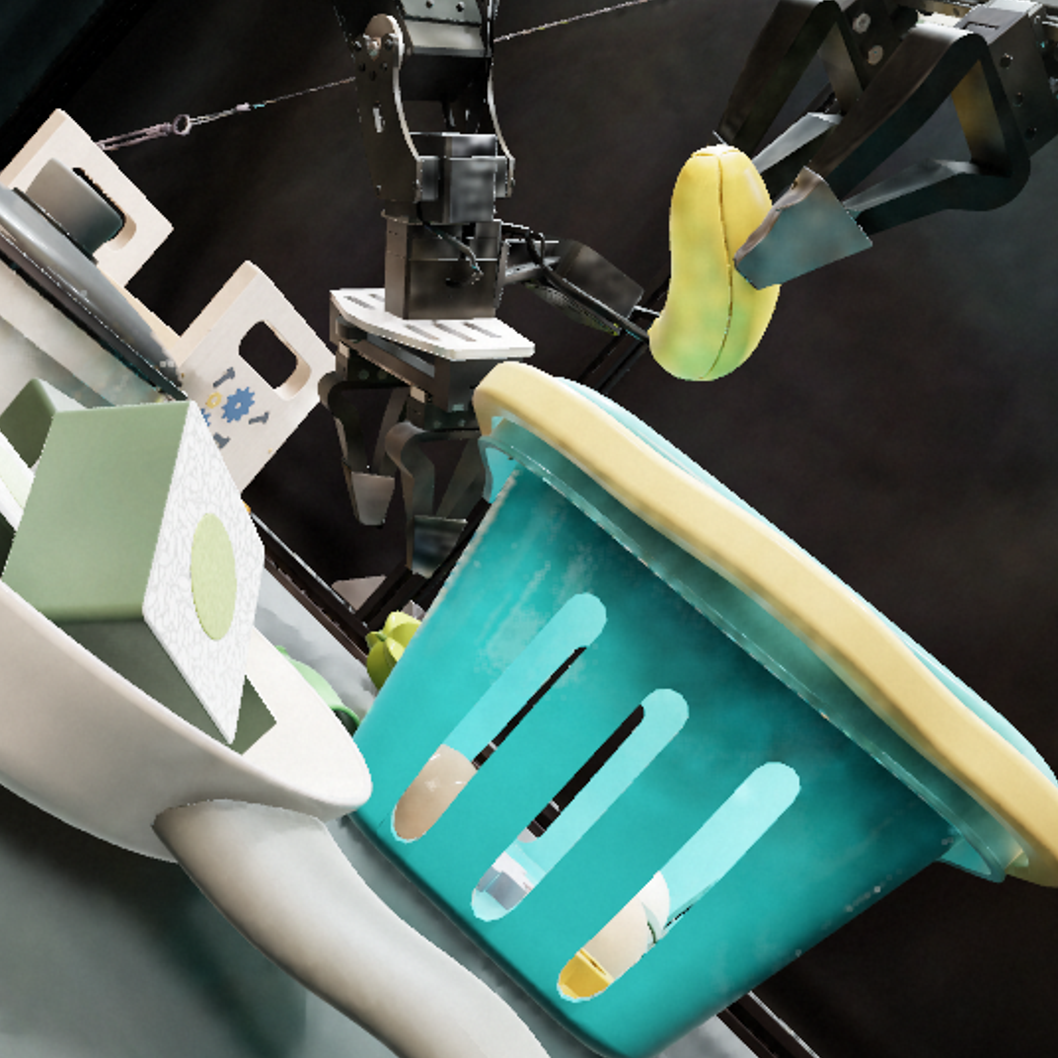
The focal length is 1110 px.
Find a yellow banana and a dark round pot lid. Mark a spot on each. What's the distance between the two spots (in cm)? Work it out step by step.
Yellow banana: at (727, 306), depth ≈ 34.6 cm
Dark round pot lid: at (58, 222), depth ≈ 32.4 cm
Offset in the image plane ≈ 20.3 cm
Depth offset = 34.6 - 32.4 = 2.2 cm
Straight-line distance = sqrt(offset in the image plane^2 + depth offset^2) = sqrt(20.3^2 + 2.2^2) = 20.4 cm
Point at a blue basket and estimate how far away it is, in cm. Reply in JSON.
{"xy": [745, 764], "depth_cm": 27.4}
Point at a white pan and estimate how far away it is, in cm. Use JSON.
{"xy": [182, 804], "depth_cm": 15.2}
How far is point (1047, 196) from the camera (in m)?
0.628
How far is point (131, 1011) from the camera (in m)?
0.143
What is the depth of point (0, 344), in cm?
29.1
